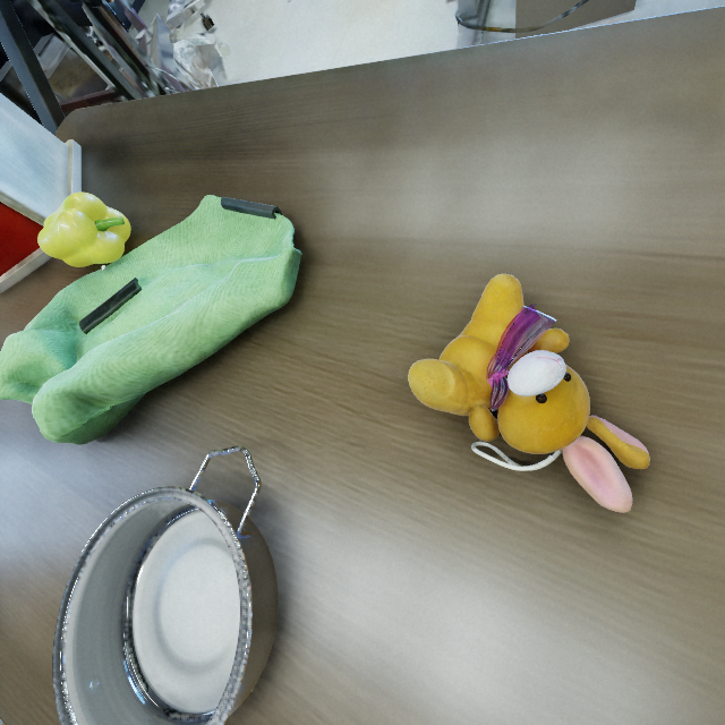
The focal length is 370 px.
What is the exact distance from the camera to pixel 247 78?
1684 mm

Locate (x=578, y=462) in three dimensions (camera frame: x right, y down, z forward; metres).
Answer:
(0.075, 0.035, 0.127)

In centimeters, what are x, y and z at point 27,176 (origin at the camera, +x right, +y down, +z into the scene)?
(-28.3, -15.8, 31.1)

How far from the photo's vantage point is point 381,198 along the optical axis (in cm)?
21.9

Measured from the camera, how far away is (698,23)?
0.605 ft

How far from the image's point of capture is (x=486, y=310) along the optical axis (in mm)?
142

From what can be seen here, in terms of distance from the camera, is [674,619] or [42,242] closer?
[674,619]

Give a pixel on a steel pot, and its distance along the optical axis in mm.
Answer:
(188, 630), 169 mm

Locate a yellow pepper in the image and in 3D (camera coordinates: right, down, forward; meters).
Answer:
[103,229], at (-0.193, -0.099, 0.273)

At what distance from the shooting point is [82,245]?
264 millimetres

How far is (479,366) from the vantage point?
13.4 centimetres

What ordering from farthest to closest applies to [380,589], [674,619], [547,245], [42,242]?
[42,242], [547,245], [380,589], [674,619]

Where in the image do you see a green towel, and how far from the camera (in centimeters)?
(205,288), 21.5 centimeters

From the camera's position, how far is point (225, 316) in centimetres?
19.6

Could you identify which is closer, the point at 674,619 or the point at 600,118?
the point at 674,619

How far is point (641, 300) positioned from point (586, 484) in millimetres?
81

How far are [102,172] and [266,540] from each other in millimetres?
384

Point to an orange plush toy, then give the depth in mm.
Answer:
(484,355), 135 mm

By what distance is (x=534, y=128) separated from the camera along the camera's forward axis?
7.77 inches

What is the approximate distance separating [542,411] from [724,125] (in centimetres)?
16.3

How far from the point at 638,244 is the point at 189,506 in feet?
0.801
